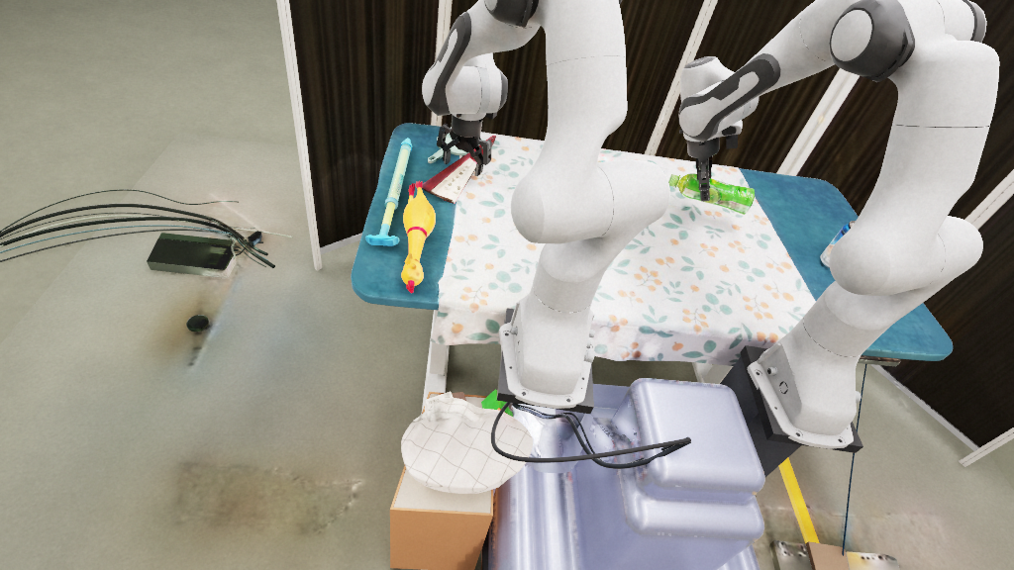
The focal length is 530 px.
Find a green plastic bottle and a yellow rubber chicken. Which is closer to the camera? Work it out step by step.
Green plastic bottle: at (720, 197), depth ≈ 135.2 cm
Yellow rubber chicken: at (414, 212), depth ≈ 116.2 cm
Depths: 116.2 < 135.2
Closer to the camera: yellow rubber chicken
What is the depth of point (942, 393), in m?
1.89
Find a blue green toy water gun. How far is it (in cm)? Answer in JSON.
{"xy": [393, 239], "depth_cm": 114.7}
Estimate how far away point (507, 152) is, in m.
1.52
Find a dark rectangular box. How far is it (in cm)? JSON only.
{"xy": [197, 258], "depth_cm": 196.2}
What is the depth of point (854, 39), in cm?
74.8
